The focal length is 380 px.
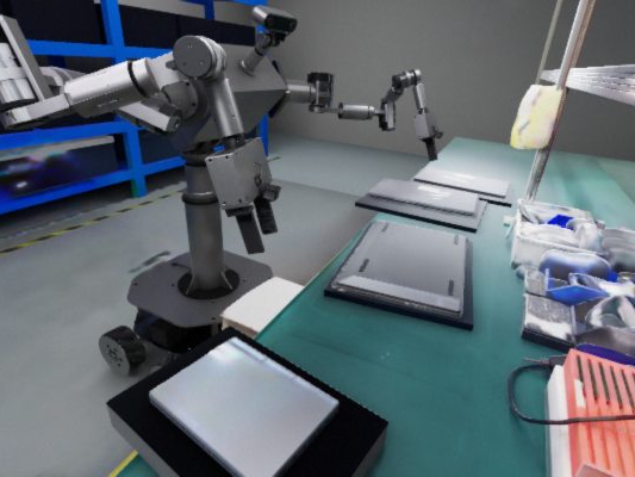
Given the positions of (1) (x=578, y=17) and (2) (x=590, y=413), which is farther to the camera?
(1) (x=578, y=17)

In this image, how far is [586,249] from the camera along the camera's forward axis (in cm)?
87.1

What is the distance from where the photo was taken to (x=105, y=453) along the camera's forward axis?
4.198ft

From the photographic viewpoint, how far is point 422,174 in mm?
1649

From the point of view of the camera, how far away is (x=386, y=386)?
597 mm

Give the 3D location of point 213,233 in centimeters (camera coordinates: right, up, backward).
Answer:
(-39.8, 2.1, -149.6)

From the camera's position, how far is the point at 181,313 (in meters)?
1.454

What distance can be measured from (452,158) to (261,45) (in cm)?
137.0

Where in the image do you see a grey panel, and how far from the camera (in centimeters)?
(418, 196), 135.5 centimeters

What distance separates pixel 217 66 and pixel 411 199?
0.906 meters

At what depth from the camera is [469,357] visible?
664mm

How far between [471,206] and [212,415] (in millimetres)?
1091

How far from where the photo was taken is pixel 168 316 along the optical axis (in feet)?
4.699

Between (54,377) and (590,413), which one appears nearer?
(590,413)

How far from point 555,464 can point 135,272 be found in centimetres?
228.6

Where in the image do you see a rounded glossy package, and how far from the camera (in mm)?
(592, 268), 815 mm

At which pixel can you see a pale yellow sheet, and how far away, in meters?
[537,105], 1.084 meters

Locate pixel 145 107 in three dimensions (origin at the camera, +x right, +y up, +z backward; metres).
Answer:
(-0.364, 0.279, -0.835)

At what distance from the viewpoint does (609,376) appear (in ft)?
1.654

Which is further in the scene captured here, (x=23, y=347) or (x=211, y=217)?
(x=23, y=347)
